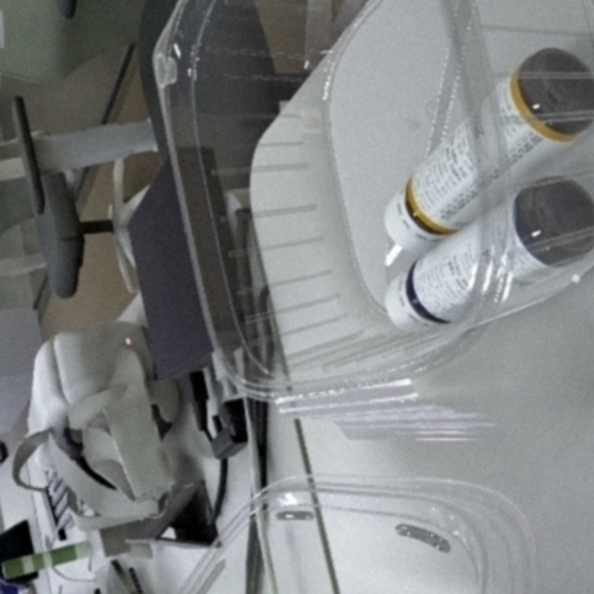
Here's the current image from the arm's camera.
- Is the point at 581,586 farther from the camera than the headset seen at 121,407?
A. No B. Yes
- A
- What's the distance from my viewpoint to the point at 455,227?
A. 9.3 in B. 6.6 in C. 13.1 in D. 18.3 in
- A
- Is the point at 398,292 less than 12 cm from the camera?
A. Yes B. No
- B
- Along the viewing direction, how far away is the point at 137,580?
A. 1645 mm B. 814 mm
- B
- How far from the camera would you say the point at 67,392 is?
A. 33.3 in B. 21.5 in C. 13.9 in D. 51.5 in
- B
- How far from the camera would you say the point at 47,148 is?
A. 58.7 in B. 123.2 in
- A
